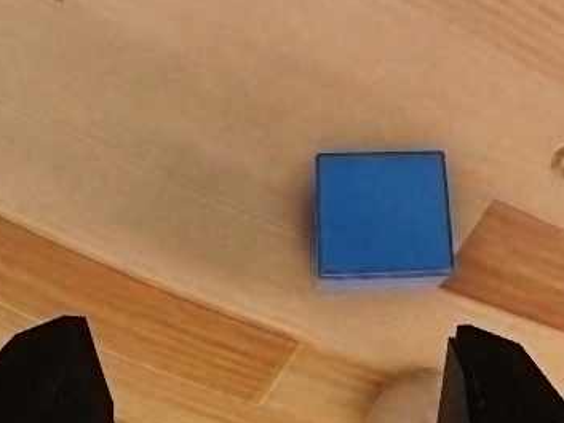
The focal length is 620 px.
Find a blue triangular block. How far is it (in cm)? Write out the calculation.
Pixel: (365, 246)
Edge pixels: (316, 224), (450, 221)
Span in the image = √((450 - 316)² + (224 - 221)²) = 134 px
Physical span ≈ 2.9 cm
Depth = focal length × physical span / span in the image = 620 × 2.9 / 134 = 13.4 cm
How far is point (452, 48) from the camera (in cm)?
12.8
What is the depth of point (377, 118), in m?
0.14
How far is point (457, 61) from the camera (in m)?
0.13
